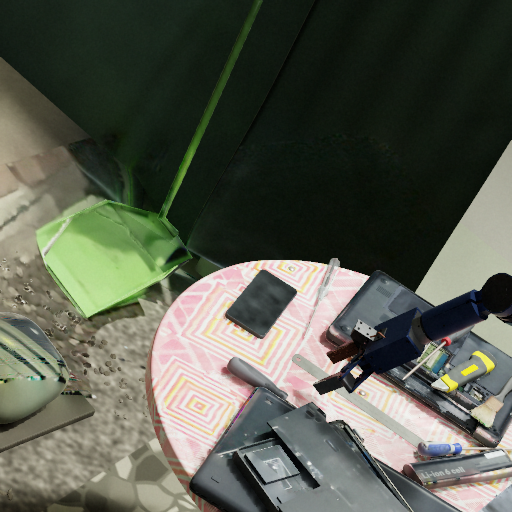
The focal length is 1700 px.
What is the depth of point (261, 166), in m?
3.609
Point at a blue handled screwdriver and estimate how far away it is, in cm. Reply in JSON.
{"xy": [421, 448], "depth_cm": 268.9}
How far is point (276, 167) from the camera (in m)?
3.598
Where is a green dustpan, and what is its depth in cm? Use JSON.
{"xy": [124, 254], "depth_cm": 380.9}
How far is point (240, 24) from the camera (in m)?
3.702
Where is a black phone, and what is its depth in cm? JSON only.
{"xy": [261, 317], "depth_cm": 278.6}
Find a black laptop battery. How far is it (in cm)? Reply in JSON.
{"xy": [480, 472], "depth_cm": 269.8}
